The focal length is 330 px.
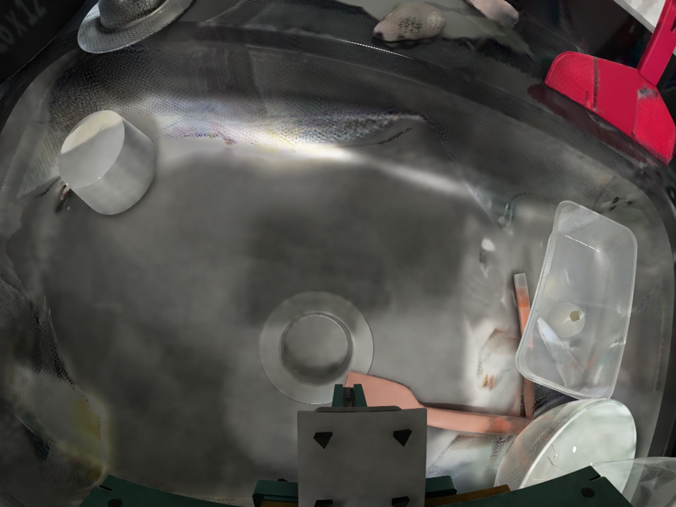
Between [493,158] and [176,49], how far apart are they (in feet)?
0.80

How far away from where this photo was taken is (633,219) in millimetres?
215

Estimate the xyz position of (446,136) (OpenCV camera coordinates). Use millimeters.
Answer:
(79, -84, 218)

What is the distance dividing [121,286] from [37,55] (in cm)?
20.1

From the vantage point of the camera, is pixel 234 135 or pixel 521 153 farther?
pixel 234 135

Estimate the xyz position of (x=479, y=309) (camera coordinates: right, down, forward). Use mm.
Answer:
(117, 46, 250)

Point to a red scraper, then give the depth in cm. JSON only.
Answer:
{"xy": [636, 111], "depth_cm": 14.8}

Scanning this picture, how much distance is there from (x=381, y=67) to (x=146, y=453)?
0.33 meters

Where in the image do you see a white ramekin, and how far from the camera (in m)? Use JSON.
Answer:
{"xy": [110, 171], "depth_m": 0.194}

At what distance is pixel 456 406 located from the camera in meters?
0.23

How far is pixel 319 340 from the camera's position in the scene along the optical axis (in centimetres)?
25.3

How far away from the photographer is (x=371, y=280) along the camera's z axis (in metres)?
0.25

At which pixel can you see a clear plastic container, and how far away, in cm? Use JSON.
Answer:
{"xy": [572, 354], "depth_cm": 22.1}

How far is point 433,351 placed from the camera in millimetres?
240

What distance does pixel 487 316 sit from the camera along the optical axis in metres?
0.25

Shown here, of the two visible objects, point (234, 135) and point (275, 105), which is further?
point (234, 135)

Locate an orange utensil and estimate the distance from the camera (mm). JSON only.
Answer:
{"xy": [521, 294], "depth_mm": 247}

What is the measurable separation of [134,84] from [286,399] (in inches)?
11.19

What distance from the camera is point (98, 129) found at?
19.5 cm

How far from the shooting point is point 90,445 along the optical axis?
0.639ft
